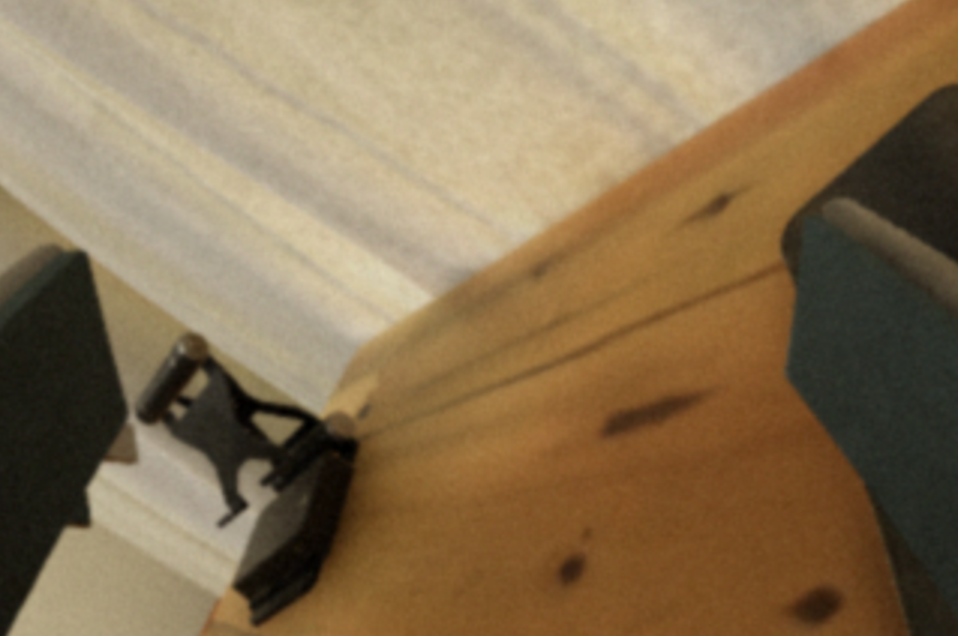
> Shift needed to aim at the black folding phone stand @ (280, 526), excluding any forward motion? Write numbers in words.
left: ten centimetres / down: twenty-eight centimetres
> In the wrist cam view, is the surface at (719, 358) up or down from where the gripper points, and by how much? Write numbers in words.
down: eight centimetres
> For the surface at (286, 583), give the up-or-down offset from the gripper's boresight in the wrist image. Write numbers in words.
down: twenty-nine centimetres
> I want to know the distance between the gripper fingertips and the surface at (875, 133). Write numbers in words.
twenty-one centimetres
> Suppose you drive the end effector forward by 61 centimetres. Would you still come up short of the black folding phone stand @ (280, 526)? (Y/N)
N
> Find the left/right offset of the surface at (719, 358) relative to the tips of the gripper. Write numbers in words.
right: nine centimetres
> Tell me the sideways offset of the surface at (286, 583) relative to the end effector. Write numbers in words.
left: ten centimetres
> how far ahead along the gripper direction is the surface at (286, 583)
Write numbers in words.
twenty-four centimetres
